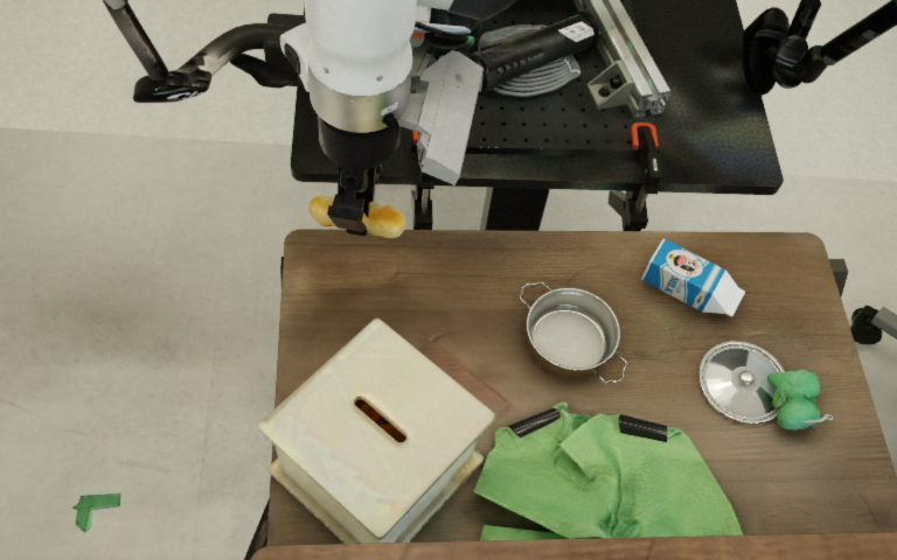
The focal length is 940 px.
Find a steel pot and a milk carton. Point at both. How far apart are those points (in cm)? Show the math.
Steel pot: pixel (572, 345), depth ≈ 101.5 cm
Milk carton: pixel (724, 293), depth ≈ 102.9 cm
Difference across the image ≈ 17.7 cm
Depth difference = 102.9 - 101.5 = 1.4 cm
Straight-line distance = √(difference across the image² + depth difference²) = √(17.7² + 1.4²) = 17.8 cm
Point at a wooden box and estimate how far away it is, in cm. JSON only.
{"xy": [338, 468], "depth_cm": 80.8}
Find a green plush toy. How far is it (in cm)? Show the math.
Pixel: (797, 398)
Opposite edges: (790, 371), (807, 426)
Size in the image = √((807 - 790)² + (426 - 371)²) = 58 px
True size ≈ 5.9 cm
Depth = focal length · true size / size in the image = 940 · 5.9 / 58 = 95.6 cm
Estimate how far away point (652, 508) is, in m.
0.90
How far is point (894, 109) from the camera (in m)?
2.27
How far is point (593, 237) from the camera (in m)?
1.09
